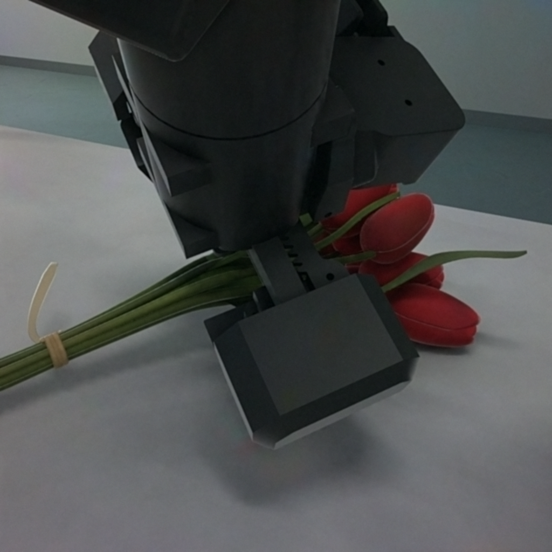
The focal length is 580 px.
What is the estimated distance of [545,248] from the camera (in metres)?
0.42

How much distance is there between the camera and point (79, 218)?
1.482 feet

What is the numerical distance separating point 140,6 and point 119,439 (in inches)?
7.57

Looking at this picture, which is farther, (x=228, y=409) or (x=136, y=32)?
(x=228, y=409)

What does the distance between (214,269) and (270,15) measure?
186 millimetres

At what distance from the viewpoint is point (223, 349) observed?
19.4 cm

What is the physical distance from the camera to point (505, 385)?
0.924 ft

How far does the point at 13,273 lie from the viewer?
14.62 inches

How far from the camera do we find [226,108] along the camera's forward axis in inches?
5.55

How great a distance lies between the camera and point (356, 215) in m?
0.30

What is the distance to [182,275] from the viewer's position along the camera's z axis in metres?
0.29

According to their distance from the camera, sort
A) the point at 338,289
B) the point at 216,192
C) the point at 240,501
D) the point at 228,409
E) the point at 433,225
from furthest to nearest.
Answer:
the point at 433,225
the point at 228,409
the point at 240,501
the point at 338,289
the point at 216,192

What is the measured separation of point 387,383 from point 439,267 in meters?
0.14

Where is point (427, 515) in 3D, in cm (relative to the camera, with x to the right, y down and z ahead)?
(5.6, 8.8, 21.4)

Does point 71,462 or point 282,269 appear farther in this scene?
point 71,462

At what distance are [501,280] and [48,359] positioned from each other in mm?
273

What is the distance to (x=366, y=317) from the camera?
193mm

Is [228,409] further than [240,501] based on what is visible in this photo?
Yes

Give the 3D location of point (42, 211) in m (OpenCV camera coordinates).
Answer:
(-0.185, -0.051, 0.462)

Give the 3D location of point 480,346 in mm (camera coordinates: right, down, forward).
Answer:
(108, 37, 310)

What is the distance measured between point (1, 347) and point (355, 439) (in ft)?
0.61

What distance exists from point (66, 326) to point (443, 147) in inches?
8.59

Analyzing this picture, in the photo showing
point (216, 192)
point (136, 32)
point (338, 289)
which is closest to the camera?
point (136, 32)
